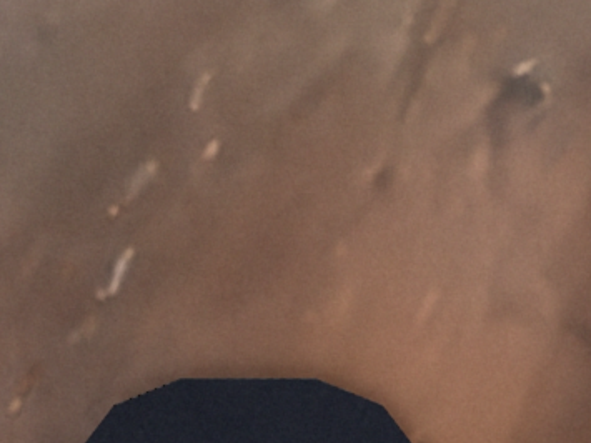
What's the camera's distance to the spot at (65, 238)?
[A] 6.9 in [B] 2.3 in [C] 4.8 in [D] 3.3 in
A
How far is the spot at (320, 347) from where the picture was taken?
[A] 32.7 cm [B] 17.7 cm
B
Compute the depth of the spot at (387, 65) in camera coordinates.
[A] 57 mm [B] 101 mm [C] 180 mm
C
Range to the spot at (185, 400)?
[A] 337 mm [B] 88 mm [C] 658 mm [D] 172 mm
D
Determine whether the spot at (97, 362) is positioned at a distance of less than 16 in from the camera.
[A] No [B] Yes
B
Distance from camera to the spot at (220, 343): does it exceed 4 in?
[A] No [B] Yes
B
